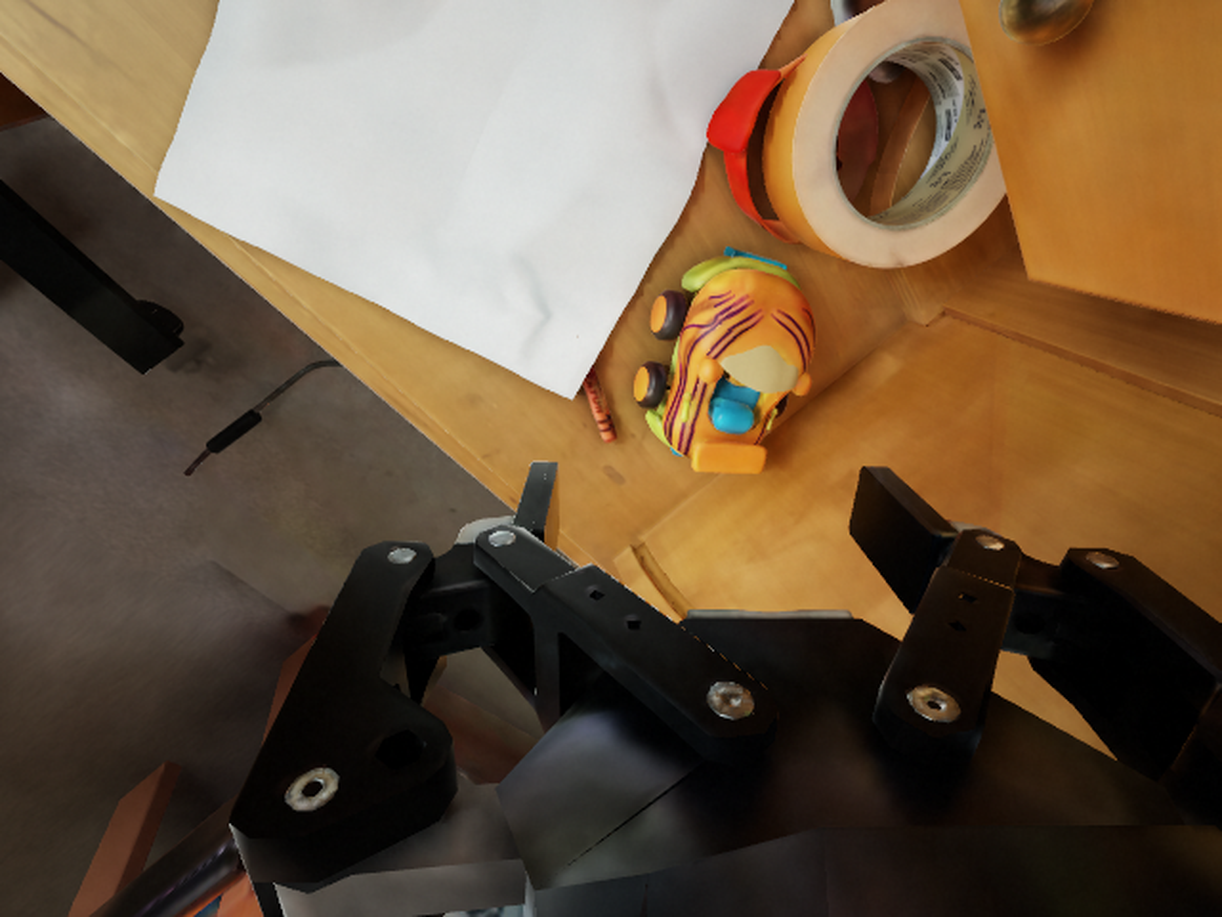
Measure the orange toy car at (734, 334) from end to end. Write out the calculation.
Actual size ≈ 12.6 cm
Edge pixels: (701, 471), (754, 254)
Apparent size = √((754 − 701)² + (471 − 254)²) = 223 px
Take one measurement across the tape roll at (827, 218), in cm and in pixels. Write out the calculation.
Actual size ≈ 11.7 cm
Edge pixels: (843, 21), (905, 267)
Apparent size = √((905 − 843)² + (267 − 21)²) = 254 px
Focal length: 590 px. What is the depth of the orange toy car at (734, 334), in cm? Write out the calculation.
Distance = focal length × actual size / apparent size = 590 × 12.6 / 223 = 33.3 cm
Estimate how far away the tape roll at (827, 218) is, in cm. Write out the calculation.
Distance = focal length × actual size / apparent size = 590 × 11.7 / 254 = 27.2 cm
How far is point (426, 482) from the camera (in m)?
1.165
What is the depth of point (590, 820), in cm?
6.8
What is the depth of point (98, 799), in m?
1.312
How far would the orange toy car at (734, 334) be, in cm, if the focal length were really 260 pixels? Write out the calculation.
Distance = focal length × actual size / apparent size = 260 × 12.6 / 223 = 14.7 cm
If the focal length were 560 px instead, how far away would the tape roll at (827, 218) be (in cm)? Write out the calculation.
Distance = focal length × actual size / apparent size = 560 × 11.7 / 254 = 25.8 cm
